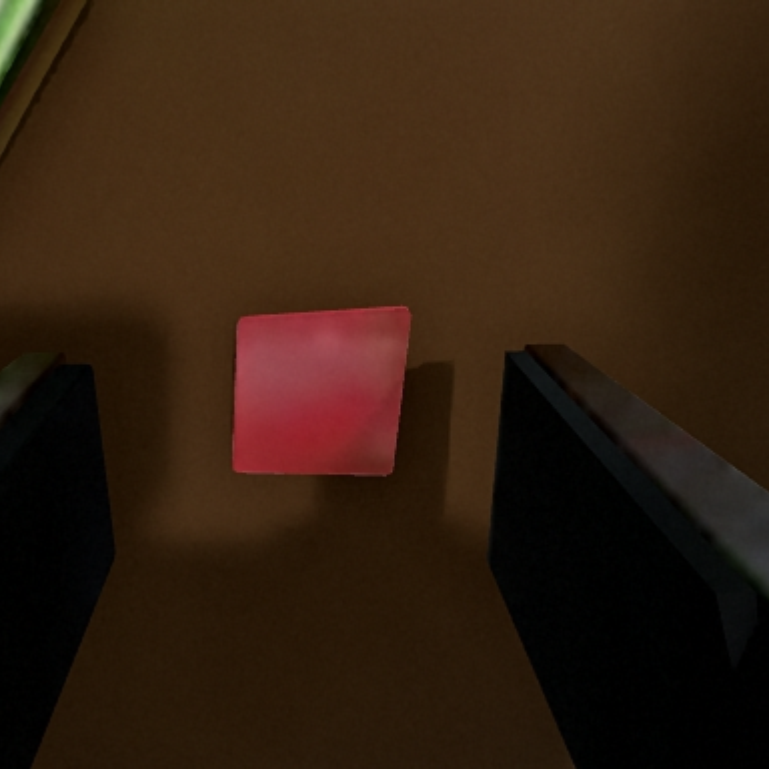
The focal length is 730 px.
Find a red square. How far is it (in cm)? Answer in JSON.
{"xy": [329, 369], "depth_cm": 9.5}
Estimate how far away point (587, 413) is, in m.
0.058
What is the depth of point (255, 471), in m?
0.100
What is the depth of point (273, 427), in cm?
9.8
